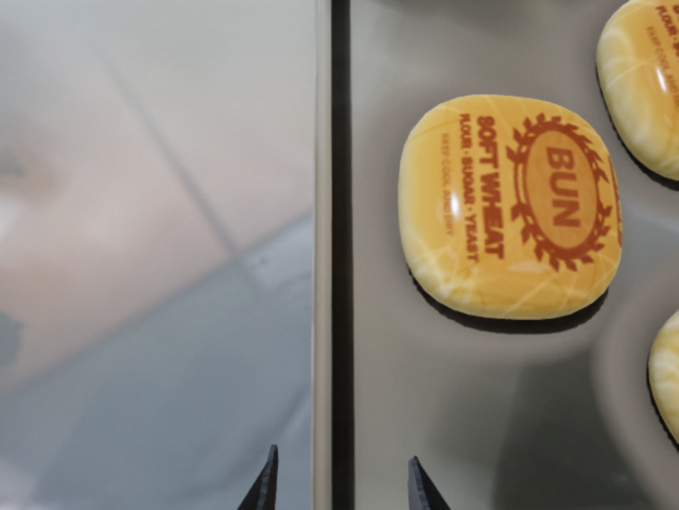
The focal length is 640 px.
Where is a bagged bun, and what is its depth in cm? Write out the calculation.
Position in the image: (492, 187)
Endpoints: (510, 95), (510, 318)
Size in pixels = 318 − 95 = 223 px
True size ≈ 9.2 cm
Depth = focal length × true size / size in pixels = 640 × 9.2 / 223 = 26.4 cm
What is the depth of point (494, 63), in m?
0.303
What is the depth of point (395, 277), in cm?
26.7
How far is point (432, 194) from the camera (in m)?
0.248
